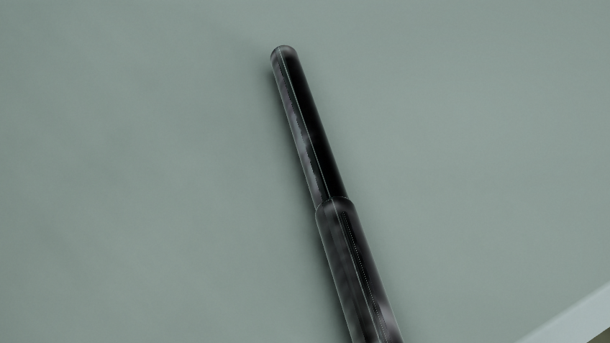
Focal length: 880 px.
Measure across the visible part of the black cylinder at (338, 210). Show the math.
Real size ≈ 1.3 cm
Opposite edges: (315, 218), (354, 205)
Size in the image = sqrt((354 - 315)^2 + (218 - 205)^2) = 41 px
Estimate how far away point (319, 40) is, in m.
0.362
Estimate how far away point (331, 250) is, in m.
0.251
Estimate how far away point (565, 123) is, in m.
0.325
